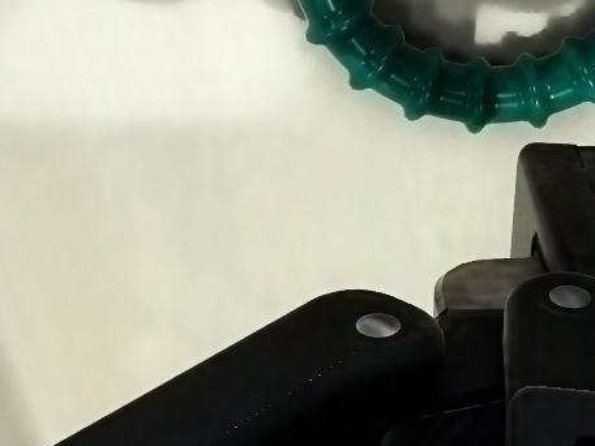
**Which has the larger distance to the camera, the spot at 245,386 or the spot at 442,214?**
I think the spot at 442,214.

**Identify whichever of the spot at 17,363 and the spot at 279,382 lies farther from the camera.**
The spot at 17,363 is more distant.

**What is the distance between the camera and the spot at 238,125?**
217 millimeters or so.

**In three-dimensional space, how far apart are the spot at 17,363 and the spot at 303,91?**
About 70 millimeters, straight-line.

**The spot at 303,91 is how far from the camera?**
The camera is 214 millimeters from the spot at 303,91.

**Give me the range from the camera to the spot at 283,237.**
I'd estimate 226 millimeters.

